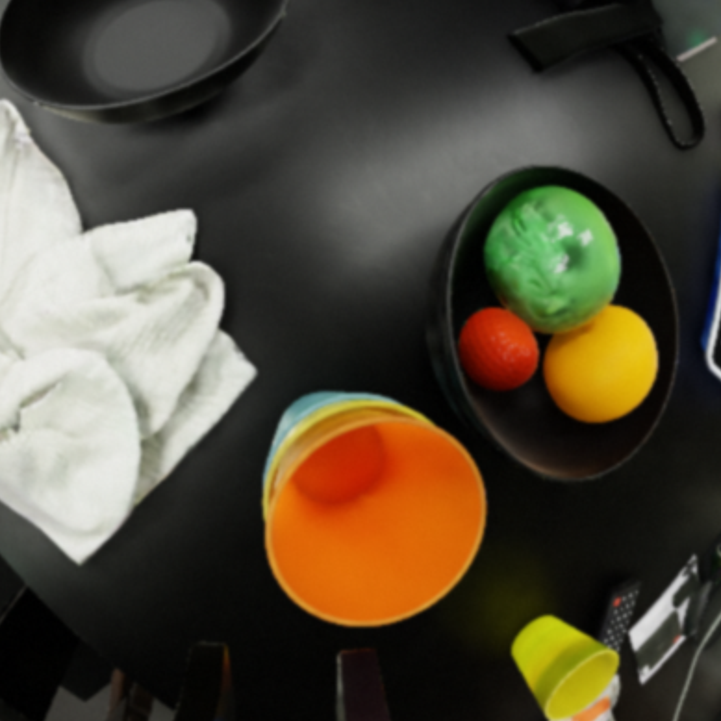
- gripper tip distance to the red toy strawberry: 18.0 cm
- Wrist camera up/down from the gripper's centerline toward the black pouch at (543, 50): up
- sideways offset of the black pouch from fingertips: right by 19.0 cm
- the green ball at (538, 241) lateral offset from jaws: right by 11.5 cm
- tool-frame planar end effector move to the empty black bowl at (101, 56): left by 13.1 cm; up by 25.6 cm
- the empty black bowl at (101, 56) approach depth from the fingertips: 16.3 cm
